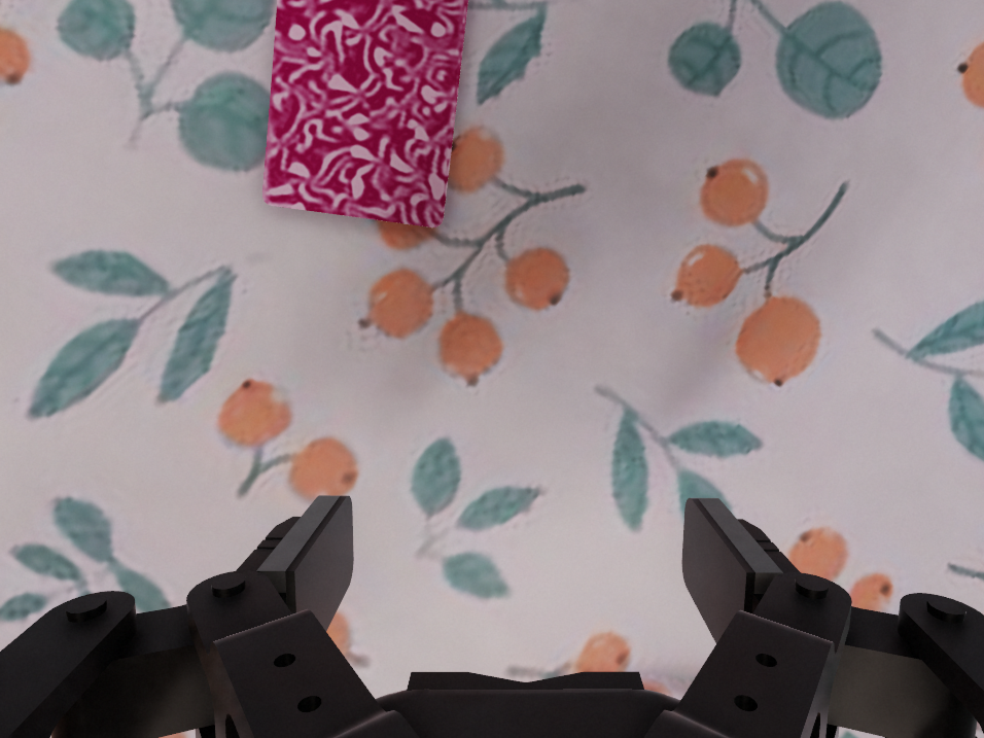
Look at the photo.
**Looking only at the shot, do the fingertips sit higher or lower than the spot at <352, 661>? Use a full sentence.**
In the shot, the fingertips appear higher than the spot at <352, 661>.

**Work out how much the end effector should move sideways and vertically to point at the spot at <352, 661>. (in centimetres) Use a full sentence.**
To line the gripper up with the spot at <352, 661>, it should move 5.9 cm to the left and 7.6 cm down.

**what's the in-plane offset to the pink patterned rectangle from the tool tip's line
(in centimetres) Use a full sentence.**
The sideways and vertical offset from the gripper's axis to the pink patterned rectangle is 5.6 cm to the left and 10.9 cm up.

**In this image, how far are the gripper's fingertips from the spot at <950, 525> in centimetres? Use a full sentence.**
The gap between the jaw tips and the spot at <950, 525> is about 16.6 cm.

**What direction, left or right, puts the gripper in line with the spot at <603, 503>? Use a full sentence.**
Compared with the jaws, the spot at <603, 503> is off to the right.

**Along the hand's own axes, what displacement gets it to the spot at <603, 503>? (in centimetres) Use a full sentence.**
The TCP reaches the spot at <603, 503> after a tool-frame translation of 3.0 cm to the right, 1.9 cm down and 5.8 cm forward.

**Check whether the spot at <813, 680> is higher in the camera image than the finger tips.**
No.

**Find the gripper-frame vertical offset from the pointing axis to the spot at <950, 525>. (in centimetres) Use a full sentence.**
The up/down offset of the spot at <950, 525> from the tool axis, in the end effector's frame, is 2.8 cm down.

